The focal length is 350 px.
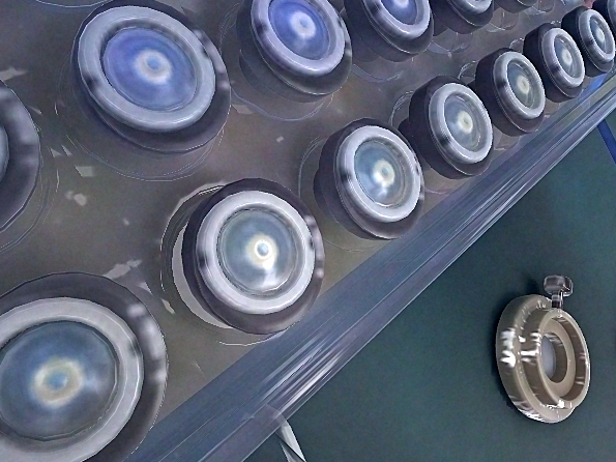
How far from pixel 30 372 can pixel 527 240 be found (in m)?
0.25

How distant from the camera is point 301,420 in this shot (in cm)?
12.2

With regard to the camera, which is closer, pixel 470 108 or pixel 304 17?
pixel 304 17

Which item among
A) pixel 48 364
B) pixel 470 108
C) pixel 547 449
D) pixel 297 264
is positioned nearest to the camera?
pixel 48 364

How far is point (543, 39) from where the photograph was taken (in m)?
0.20

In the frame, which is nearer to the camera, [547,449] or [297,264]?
[297,264]

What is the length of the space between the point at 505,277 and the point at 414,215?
123 millimetres

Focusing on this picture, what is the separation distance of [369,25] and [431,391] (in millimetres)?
148

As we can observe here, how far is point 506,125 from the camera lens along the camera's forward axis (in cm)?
16.7

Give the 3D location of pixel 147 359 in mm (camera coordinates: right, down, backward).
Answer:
(-33, 26, -62)

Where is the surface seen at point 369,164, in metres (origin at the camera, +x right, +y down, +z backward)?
(0.015, -0.019, -0.109)

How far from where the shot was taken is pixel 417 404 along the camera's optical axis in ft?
0.51

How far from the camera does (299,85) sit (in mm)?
104

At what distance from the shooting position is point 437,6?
0.530ft

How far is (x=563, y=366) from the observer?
8.14 inches

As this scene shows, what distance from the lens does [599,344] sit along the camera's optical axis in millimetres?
252

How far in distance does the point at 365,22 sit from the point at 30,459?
0.489 ft

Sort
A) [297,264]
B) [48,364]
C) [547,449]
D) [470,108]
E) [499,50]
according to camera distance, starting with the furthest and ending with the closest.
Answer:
[547,449] > [499,50] > [470,108] > [297,264] > [48,364]

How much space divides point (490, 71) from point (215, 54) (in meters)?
0.12

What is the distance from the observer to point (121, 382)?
5.7cm

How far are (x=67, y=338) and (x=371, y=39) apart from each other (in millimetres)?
131

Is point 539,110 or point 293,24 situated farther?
point 539,110

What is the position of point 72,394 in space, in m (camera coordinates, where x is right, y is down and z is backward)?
(-0.042, 0.029, -0.052)
